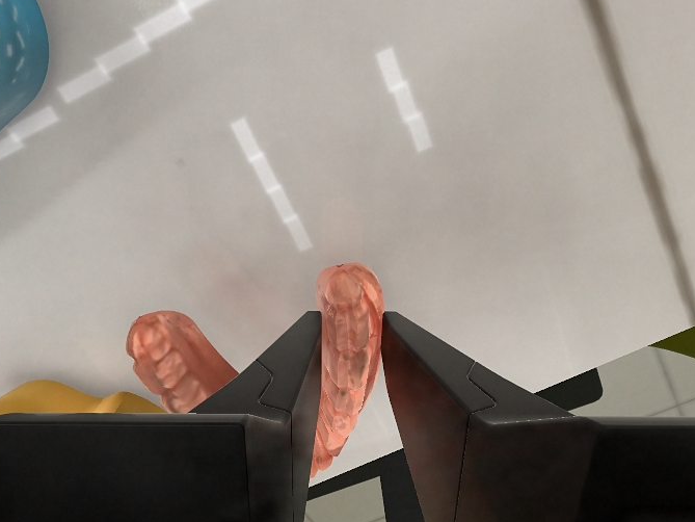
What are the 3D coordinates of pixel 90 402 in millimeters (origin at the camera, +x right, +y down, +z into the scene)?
(-108, 57, 153)

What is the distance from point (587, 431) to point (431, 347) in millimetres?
46

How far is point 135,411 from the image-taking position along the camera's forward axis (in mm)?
151

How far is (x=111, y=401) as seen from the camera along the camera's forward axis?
0.15m

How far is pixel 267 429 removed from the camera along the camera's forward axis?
44 millimetres

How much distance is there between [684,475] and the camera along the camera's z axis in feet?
0.13

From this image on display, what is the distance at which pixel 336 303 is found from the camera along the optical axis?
0.10 m

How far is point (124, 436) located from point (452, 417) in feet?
0.16

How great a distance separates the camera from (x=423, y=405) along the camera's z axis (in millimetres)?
78

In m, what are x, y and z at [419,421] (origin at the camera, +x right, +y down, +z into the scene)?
(0.013, 0.031, 0.081)

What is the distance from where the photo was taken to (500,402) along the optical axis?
6.4 centimetres

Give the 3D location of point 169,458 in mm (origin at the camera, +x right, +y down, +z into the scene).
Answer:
(-17, 18, 35)

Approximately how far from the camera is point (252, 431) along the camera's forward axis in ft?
0.12

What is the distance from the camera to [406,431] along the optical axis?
3.49 inches
